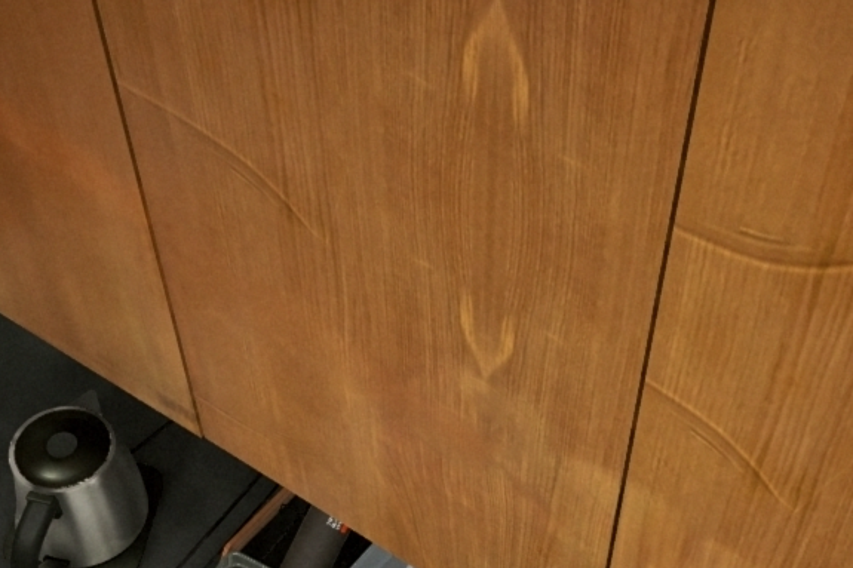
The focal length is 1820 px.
<question>Hey, how wide's the kettle jug located at (77, 473)?</question>
<answer>Approximately 0.15 m</answer>
<question>Quick one: depth of the dark flask located at (310, 550)?</question>
<answer>Approximately 2.19 m</answer>
<question>Any idea how far the dark flask located at (310, 550) is from the kettle jug located at (77, 473)?</question>
<answer>Approximately 0.29 m</answer>
